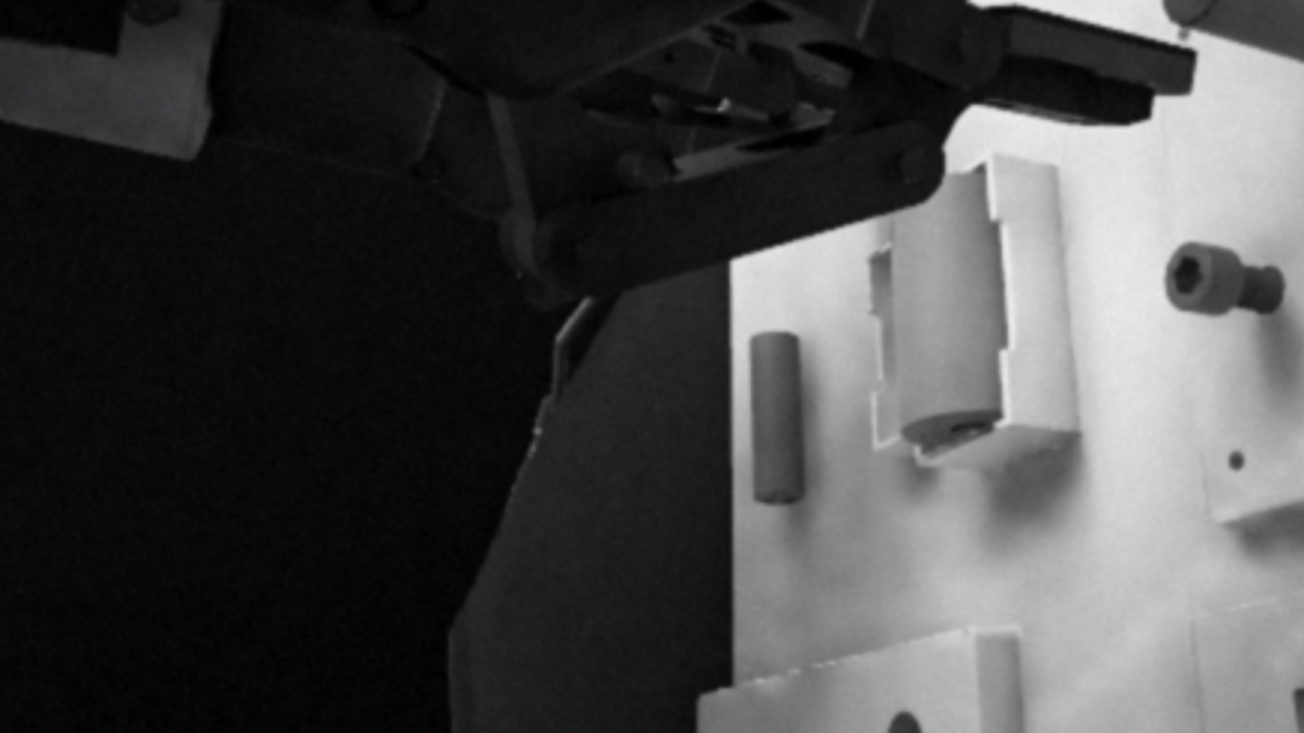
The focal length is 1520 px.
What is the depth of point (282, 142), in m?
0.353
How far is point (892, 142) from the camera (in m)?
0.213
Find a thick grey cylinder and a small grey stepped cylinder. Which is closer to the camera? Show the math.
Thick grey cylinder: pixel (940, 387), depth ~ 33.3 cm
Small grey stepped cylinder: pixel (1254, 288), depth ~ 27.6 cm
Depths: 27.6 < 33.3
Answer: small grey stepped cylinder
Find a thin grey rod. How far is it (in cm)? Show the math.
Pixel: (782, 474)
Opposite edges: (773, 332), (780, 505)
Size in the image = sqrt((780 - 773)**2 + (505 - 332)**2) = 173 px
True size ~ 5.2 cm
Distance from the camera = focal length * true size / size in the image = 1520 * 5.2 / 173 = 45.7 cm
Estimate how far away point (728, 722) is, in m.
0.440
